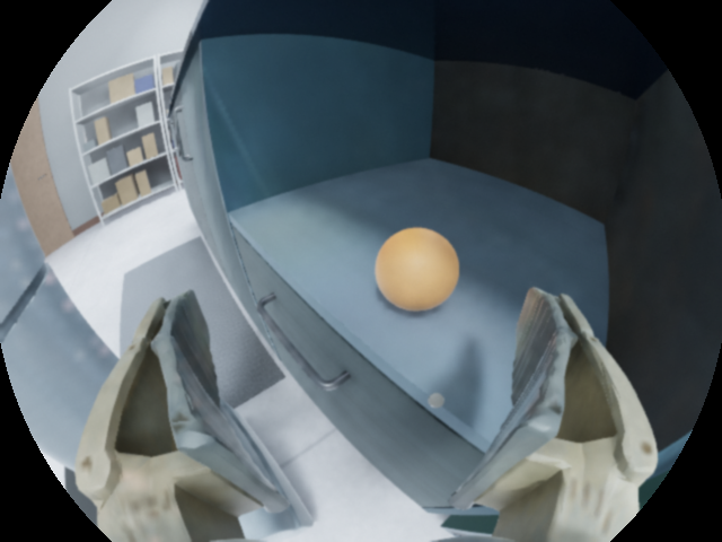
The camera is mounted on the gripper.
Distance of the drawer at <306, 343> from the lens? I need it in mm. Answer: roughly 320 mm
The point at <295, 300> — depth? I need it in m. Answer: roughly 0.271 m
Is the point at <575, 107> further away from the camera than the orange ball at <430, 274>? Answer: yes
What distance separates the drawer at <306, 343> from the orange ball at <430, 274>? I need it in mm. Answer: roughly 216 mm
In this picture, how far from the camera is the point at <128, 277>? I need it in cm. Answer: roughly 111.4 cm
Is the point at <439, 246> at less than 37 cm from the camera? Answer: yes
